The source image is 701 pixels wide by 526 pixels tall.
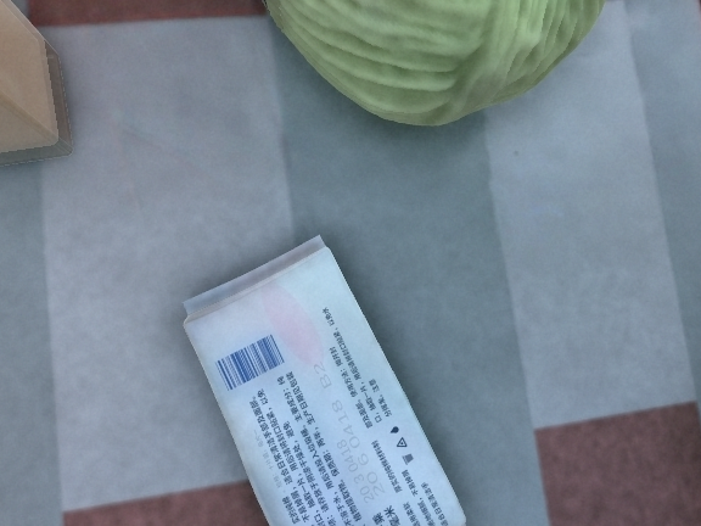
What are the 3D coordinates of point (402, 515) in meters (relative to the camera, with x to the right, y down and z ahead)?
(0.013, 0.063, 0.138)

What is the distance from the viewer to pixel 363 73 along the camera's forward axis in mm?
131

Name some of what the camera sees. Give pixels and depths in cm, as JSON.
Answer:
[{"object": "white tissue pack", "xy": [330, 437], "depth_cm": 13.9}]

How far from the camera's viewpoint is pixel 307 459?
0.452 feet

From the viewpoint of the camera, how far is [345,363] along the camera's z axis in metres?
0.141

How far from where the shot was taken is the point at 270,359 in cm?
14.0

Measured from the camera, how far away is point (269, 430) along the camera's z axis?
0.138 m

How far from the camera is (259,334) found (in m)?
0.140

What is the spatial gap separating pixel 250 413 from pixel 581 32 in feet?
0.413

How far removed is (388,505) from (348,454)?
16mm

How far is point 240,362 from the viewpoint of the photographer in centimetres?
13.9

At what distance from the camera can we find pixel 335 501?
13.7cm

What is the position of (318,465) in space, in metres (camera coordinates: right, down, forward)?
(-0.008, 0.050, 0.138)

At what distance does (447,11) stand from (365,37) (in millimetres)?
18

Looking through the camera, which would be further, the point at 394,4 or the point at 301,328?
the point at 301,328
